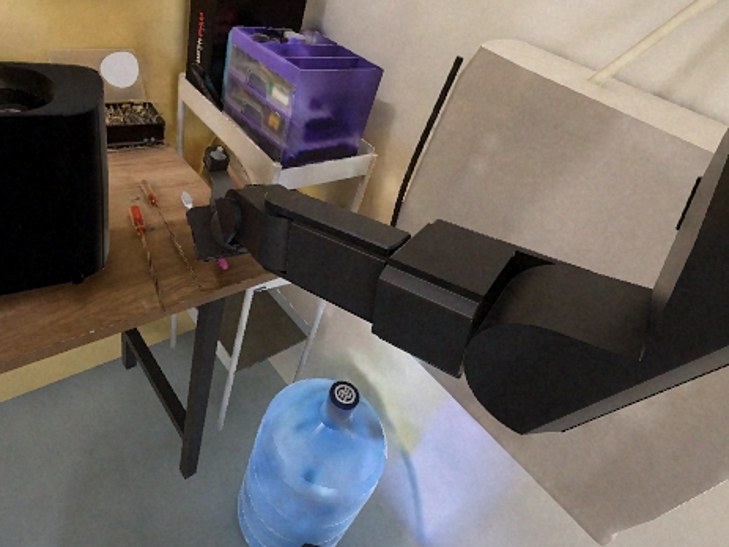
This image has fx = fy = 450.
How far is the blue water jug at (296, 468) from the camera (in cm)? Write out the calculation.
Real size ≈ 23.3 cm
Edges: (253, 447), (365, 503)
Apparent size = sqrt((365 - 253)^2 + (503 - 447)^2) = 125 px
Distance = focal length * real size / apparent size = 450 * 23.3 / 125 = 83.9 cm
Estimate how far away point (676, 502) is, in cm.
45.8
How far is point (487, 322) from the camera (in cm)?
32.3
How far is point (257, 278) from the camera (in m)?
0.634
